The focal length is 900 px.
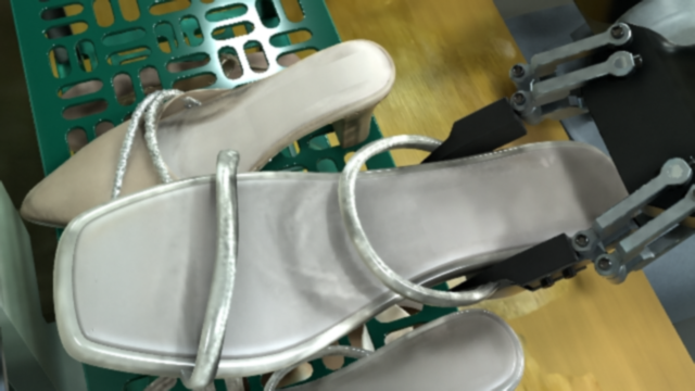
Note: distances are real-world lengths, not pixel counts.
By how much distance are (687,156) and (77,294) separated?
9.33 inches

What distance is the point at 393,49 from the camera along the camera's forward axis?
131.3cm

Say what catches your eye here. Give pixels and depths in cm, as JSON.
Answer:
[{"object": "grey heeled sandal", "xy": [373, 241], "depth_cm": 39.0}]

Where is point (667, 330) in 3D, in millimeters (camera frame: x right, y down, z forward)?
(387, 163, 1088)

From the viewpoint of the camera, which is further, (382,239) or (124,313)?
(382,239)

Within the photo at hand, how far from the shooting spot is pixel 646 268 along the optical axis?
50.59 inches

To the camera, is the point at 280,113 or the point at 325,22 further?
the point at 325,22

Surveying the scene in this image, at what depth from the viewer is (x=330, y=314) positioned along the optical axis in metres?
0.372

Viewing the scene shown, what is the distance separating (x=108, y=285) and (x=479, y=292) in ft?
0.494

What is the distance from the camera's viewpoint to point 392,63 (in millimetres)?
617

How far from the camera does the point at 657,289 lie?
1.296 metres

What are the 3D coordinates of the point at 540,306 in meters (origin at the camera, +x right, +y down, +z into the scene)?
(0.235, 0.136, 1.099)

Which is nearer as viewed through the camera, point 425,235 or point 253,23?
point 425,235

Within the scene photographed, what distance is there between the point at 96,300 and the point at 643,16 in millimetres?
840

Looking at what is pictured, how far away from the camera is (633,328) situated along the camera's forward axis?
1088mm

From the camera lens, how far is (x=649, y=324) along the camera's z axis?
109.2 cm

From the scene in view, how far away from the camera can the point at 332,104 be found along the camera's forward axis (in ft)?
1.987

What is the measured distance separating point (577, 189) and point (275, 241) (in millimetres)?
141
